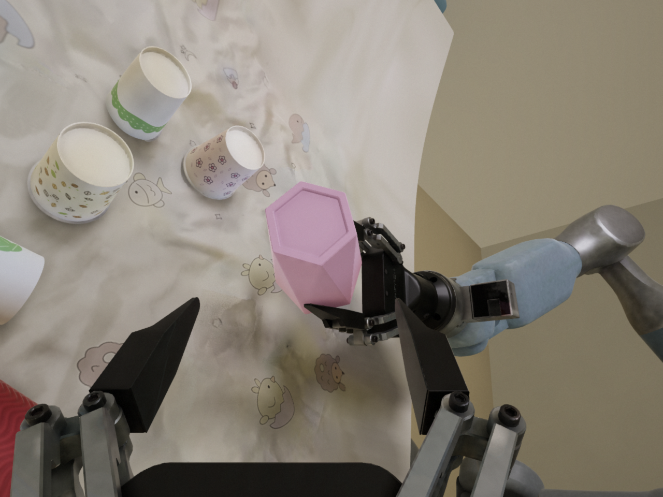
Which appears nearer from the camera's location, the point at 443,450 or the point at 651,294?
the point at 443,450

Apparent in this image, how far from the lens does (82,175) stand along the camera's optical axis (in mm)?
274

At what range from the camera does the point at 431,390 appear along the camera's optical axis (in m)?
0.109

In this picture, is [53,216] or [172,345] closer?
[172,345]

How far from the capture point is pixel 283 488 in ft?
0.268

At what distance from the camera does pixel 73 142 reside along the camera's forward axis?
0.276 metres

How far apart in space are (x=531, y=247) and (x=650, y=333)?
25.2 cm

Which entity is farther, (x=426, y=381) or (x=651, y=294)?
(x=651, y=294)

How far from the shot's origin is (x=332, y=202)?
20.9 centimetres

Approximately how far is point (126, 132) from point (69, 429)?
1.154ft

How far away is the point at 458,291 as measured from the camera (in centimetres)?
40.3

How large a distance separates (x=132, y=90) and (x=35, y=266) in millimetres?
183

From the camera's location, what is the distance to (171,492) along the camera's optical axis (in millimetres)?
81

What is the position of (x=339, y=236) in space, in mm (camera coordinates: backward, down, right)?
(-201, -6, 4)

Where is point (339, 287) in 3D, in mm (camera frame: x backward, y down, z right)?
(-238, 25, 5)

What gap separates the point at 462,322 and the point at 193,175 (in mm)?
352

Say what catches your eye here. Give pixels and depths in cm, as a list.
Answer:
- white paper cup (156, 78): 33.7 cm
- pale pink patterned paper cup (233, 148): 39.8 cm
- pink faceted plastic cup (312, 216): 20.6 cm
- leaf-patterned paper cup (86, 167): 27.8 cm

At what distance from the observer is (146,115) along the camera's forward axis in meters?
0.355
